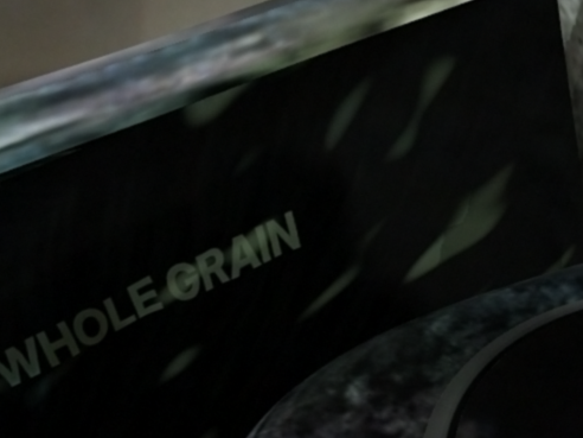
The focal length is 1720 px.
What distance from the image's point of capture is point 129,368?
0.593 metres

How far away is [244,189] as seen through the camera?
59.5cm

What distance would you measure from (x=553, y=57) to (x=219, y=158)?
148 millimetres

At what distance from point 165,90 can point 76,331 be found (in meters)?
0.085

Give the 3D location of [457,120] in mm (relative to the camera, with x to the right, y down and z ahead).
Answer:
(61, -36, 634)

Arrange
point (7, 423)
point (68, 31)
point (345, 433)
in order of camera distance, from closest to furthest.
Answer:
point (345, 433), point (7, 423), point (68, 31)

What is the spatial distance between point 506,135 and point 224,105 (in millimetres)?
120

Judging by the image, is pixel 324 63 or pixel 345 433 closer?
pixel 345 433

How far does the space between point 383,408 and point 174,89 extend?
173 mm

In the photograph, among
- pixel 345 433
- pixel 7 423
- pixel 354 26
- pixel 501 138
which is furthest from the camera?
pixel 501 138

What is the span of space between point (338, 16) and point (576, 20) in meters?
0.134

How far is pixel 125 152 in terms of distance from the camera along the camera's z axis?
57.3 cm

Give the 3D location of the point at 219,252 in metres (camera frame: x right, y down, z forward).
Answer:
(-0.025, 0.011, 0.594)

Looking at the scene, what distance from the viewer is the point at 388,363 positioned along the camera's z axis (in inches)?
18.00

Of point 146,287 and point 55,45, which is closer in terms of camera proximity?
point 146,287

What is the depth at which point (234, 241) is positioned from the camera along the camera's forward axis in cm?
59.7

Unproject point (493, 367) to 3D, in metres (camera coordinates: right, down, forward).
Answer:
(0.052, 0.038, 0.439)

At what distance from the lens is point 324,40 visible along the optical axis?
1.972 feet

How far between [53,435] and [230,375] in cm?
7.4

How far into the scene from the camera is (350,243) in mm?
626

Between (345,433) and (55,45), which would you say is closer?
(345,433)

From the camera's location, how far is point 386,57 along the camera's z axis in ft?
2.025

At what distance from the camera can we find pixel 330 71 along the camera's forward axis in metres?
0.607
